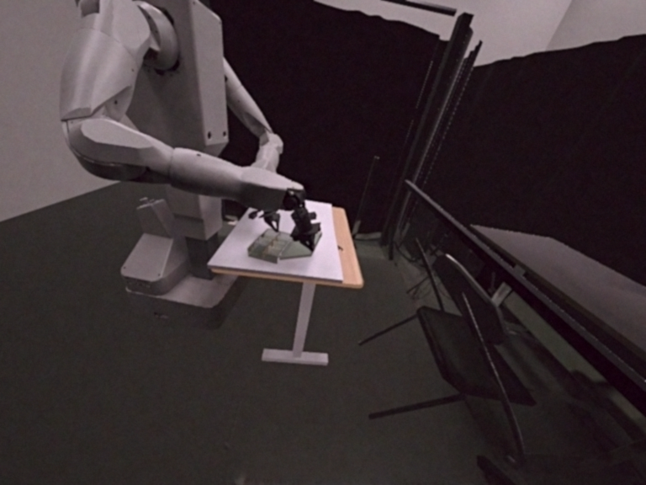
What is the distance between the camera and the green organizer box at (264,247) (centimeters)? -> 85.2
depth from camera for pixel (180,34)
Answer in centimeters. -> 67.2
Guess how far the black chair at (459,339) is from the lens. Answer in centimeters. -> 95.3
